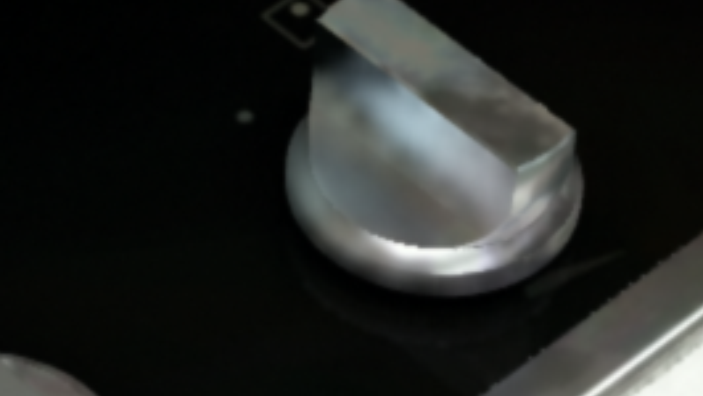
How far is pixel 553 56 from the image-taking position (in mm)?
533

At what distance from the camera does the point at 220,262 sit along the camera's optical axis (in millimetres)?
502

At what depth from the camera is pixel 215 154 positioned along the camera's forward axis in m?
0.516

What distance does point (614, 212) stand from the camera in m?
0.512

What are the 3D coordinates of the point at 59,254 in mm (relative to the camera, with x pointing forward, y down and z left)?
(501, 8, 40)

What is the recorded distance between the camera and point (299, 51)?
1.741ft

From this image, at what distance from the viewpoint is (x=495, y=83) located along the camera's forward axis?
492 mm

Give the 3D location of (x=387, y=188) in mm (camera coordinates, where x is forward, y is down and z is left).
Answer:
(498, -1, -5)

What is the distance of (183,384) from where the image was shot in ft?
1.596

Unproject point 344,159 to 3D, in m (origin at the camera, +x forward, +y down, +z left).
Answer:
(0.502, -0.005, 0.001)

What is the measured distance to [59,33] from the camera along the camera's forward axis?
53.0cm

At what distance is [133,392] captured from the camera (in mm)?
485
